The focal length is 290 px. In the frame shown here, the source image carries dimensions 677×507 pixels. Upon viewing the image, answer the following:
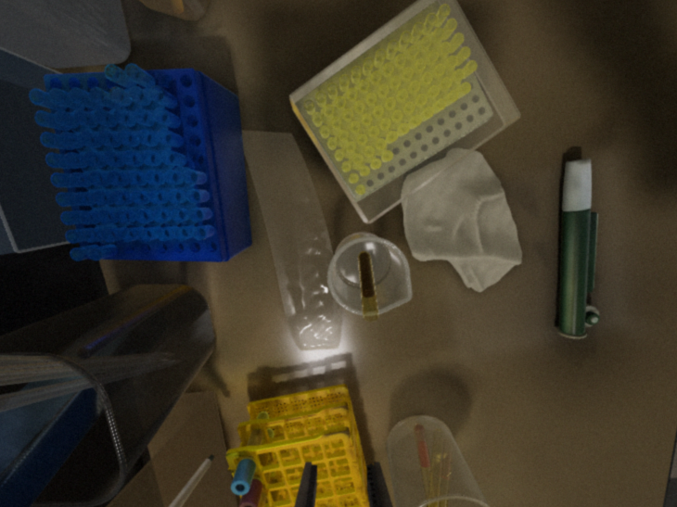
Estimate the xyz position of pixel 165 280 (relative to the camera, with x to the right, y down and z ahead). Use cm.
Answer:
(-16.9, 2.7, 28.5)

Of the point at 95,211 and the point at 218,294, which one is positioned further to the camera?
the point at 218,294

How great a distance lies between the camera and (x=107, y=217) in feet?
0.648

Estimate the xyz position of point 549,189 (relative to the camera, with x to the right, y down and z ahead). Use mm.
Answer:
(195, -59, 269)

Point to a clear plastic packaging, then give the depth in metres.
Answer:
(283, 196), 0.268 metres

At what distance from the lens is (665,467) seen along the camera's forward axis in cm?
33.6

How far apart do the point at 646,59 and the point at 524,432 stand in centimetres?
37.6

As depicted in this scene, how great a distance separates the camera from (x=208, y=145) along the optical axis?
0.201 meters

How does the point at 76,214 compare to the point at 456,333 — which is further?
the point at 456,333

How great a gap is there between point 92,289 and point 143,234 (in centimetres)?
14.5

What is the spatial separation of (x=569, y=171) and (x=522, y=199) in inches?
1.59

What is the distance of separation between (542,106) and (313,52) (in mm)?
202

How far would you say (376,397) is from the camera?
314mm

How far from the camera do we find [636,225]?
0.909ft

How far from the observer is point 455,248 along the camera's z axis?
0.262 metres

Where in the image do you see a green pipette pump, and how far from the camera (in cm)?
[577,284], 26.6 cm

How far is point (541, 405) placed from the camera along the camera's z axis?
31.7 cm

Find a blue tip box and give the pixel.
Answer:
(185, 157)

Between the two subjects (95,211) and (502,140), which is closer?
(95,211)

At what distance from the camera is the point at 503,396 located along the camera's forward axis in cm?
31.4
